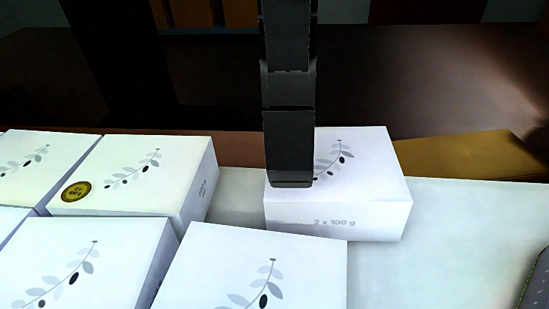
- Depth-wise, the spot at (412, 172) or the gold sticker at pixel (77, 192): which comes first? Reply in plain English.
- Going with the gold sticker at pixel (77, 192).
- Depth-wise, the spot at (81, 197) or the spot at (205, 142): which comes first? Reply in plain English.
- Going with the spot at (81, 197).
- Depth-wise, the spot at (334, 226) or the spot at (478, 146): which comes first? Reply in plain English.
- Going with the spot at (334, 226).
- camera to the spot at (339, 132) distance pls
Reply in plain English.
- I'd estimate 27.5 cm.
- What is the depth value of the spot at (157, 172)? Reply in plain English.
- 24.9 cm, roughly.
